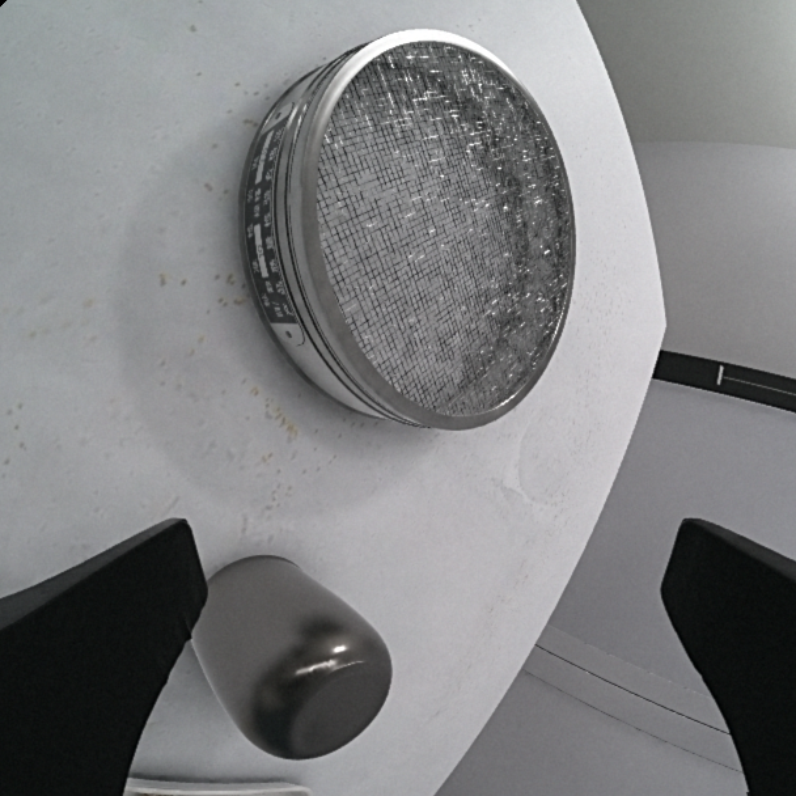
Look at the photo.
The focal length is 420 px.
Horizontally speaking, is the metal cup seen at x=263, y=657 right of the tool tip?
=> no
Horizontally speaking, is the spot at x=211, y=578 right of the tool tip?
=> no
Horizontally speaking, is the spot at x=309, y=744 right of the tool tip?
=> no
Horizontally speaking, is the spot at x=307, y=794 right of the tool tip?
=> no
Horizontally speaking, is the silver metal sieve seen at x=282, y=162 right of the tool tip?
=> no
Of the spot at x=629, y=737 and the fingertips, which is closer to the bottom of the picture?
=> the spot at x=629, y=737
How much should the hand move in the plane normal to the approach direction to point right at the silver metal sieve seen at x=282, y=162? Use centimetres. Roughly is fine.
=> 5 left, 10 up
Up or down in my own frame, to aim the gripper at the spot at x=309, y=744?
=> down
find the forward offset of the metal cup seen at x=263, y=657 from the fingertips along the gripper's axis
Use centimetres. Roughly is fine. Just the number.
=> 2
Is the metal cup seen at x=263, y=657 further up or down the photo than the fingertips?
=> down
